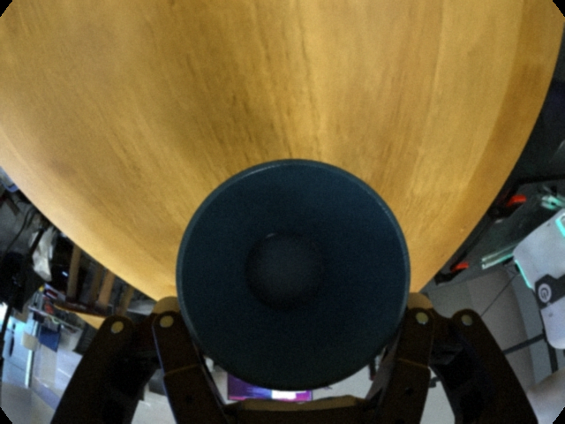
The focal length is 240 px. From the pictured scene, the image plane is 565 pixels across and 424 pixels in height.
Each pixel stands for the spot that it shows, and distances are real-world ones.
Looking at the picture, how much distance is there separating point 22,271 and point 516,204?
55.02 inches

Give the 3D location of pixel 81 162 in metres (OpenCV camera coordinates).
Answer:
(-0.184, -0.045, 0.159)

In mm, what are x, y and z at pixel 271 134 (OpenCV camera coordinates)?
(-8, -53, 155)

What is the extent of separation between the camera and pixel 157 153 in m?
0.161

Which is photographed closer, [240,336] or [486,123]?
[240,336]

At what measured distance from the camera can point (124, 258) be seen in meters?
0.301

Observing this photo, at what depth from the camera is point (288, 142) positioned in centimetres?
16.1

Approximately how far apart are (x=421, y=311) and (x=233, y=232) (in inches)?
3.30

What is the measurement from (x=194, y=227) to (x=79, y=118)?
0.525 ft

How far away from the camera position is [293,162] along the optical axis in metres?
0.077

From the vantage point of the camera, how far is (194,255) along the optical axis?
76 millimetres

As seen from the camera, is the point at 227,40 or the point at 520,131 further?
the point at 520,131

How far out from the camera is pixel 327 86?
0.128 m

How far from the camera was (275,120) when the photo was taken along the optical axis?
0.147m

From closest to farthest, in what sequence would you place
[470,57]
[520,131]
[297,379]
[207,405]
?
[207,405], [297,379], [470,57], [520,131]

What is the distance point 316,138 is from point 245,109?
0.172ft

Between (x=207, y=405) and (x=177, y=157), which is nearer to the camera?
(x=207, y=405)

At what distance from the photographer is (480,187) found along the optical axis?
0.196 meters

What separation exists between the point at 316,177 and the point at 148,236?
0.244 meters

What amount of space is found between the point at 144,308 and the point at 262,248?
1.493 m

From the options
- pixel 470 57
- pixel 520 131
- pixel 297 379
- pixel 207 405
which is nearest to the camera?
pixel 207 405

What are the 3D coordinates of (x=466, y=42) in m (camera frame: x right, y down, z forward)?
(0.118, -0.109, 0.091)

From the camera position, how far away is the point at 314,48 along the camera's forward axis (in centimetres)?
10.9
